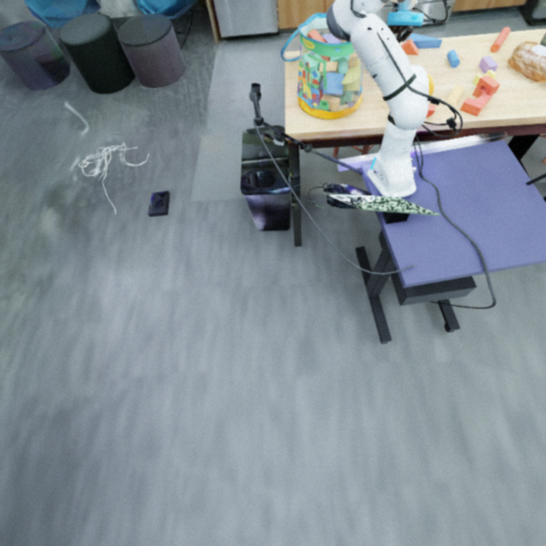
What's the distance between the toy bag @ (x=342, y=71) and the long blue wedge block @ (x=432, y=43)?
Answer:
Roughly 2.2 feet
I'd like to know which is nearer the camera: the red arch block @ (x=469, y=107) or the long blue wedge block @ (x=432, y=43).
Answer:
The red arch block
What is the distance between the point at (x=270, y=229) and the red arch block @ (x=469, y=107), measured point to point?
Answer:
Roughly 4.5 feet
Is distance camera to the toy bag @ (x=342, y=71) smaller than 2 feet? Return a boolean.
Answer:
False
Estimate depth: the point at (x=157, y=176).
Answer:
Roughly 9.1 feet
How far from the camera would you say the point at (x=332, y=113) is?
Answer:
Roughly 4.6 feet
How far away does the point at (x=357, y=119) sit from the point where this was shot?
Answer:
Roughly 4.7 feet
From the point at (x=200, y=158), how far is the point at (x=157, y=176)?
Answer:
Roughly 1.3 feet
